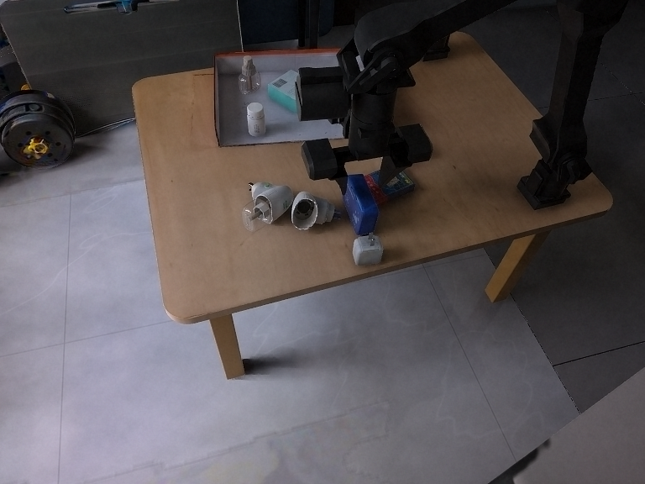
Operator: Which sits further from the lens, the white plug-in vaporizer near <307, 202> or the clear refill bottle near <249, 83>?
Robot: The clear refill bottle
Operator: For this photo, is point <341, 261> or point <509, 72> closer to the camera?
Robot: Point <341, 261>
Operator: camera-to-point <7, 17> minus camera-to-point <260, 175> in mm?
Robot: ~333mm
Operator: Is the white charger plug near <369, 249> more distant from the camera than 600mm? Yes or no?
Robot: Yes
